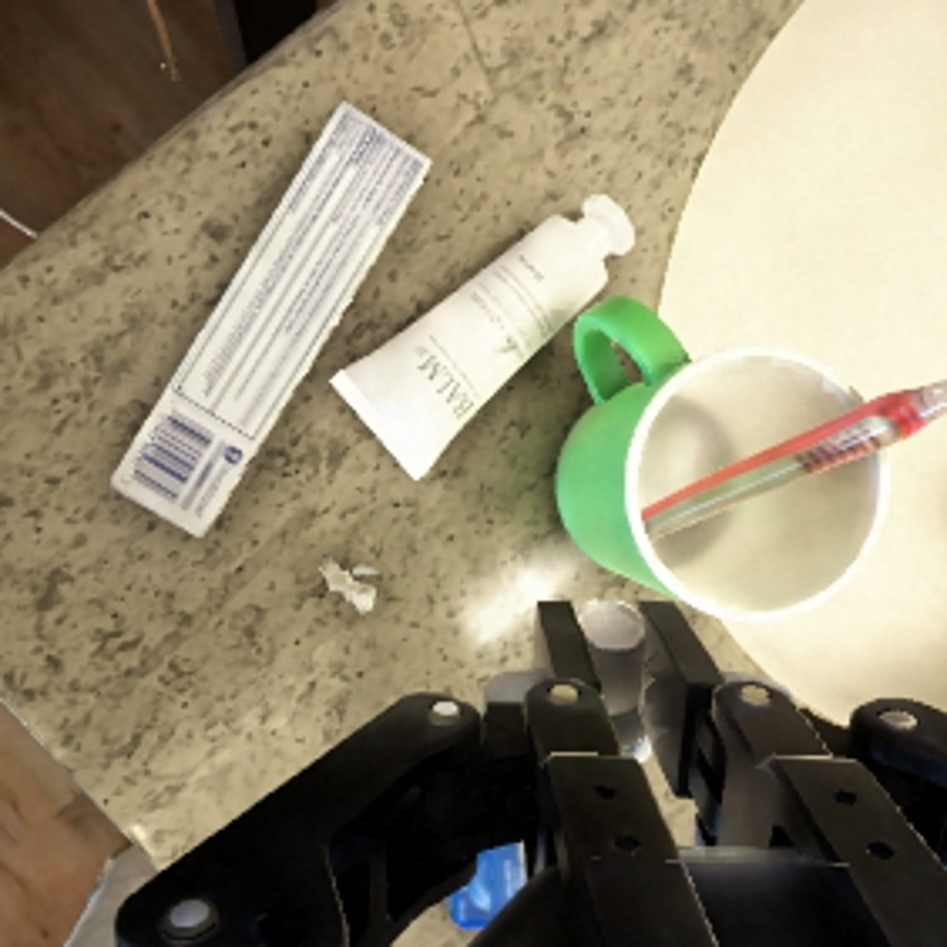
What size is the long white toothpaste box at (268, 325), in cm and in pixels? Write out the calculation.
Real size ~ 14.2 cm
Edges: (154, 513), (388, 131)
Apparent size = sqrt((388 - 154)**2 + (513 - 131)**2) = 448 px
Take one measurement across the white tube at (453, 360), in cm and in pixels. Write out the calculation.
Real size ~ 9.6 cm
Edges: (373, 430), (592, 242)
Apparent size = sqrt((592 - 373)**2 + (430 - 242)**2) = 289 px
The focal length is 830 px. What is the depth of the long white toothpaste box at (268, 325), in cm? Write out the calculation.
Distance from the camera = focal length * real size / apparent size = 830 * 14.2 / 448 = 26.3 cm
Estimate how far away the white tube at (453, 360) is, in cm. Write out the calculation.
Distance from the camera = focal length * real size / apparent size = 830 * 9.6 / 289 = 27.6 cm
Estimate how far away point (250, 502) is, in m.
0.30
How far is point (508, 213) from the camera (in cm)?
30.0
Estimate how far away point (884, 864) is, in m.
0.08
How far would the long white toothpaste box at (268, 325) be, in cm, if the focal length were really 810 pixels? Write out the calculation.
Distance from the camera = focal length * real size / apparent size = 810 * 14.2 / 448 = 25.7 cm
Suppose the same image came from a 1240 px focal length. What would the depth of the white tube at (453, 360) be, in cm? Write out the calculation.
Distance from the camera = focal length * real size / apparent size = 1240 * 9.6 / 289 = 41.2 cm
